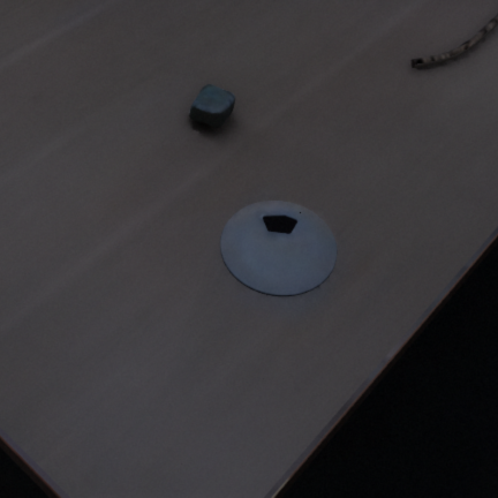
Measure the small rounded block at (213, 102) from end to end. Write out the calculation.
True size ≈ 2.7 cm
Edges: (205, 123), (220, 88)
Size in the image = √((220 − 205)² + (123 − 88)²) = 38 px
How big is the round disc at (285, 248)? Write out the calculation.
True size ≈ 7.6 cm
Edges: (220, 248), (336, 248)
Size in the image = 336 − 220 = 116 px
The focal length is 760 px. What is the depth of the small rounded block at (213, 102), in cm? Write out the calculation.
Depth = focal length × true size / size in the image = 760 × 2.7 / 38 = 54.0 cm
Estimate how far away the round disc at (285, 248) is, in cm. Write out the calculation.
Depth = focal length × true size / size in the image = 760 × 7.6 / 116 = 49.8 cm
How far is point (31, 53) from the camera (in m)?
0.59
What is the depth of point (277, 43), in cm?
61.6
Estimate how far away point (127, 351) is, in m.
0.44
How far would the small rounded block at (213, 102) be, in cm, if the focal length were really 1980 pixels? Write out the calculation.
Depth = focal length × true size / size in the image = 1980 × 2.7 / 38 = 140.7 cm
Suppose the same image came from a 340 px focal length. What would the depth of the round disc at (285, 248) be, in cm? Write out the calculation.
Depth = focal length × true size / size in the image = 340 × 7.6 / 116 = 22.3 cm
